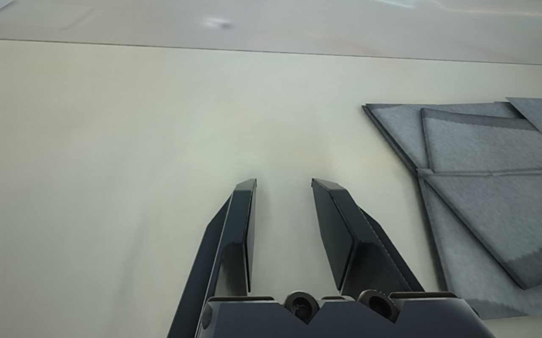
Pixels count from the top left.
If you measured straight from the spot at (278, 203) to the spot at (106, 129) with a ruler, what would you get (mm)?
~149 millimetres
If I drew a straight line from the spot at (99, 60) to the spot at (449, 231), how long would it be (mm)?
~335 millimetres
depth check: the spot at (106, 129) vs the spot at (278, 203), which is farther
The spot at (106, 129)
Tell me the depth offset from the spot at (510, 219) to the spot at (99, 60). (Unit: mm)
~80 millimetres
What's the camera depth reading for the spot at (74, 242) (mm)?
~110 millimetres
